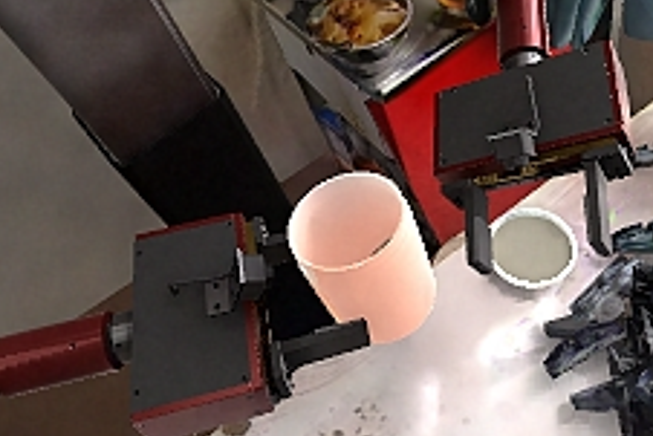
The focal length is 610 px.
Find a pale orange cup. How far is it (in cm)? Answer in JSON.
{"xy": [339, 246], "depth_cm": 48.5}
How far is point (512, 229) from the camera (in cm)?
62.4
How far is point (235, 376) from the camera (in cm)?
39.9
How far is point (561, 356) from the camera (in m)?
0.518
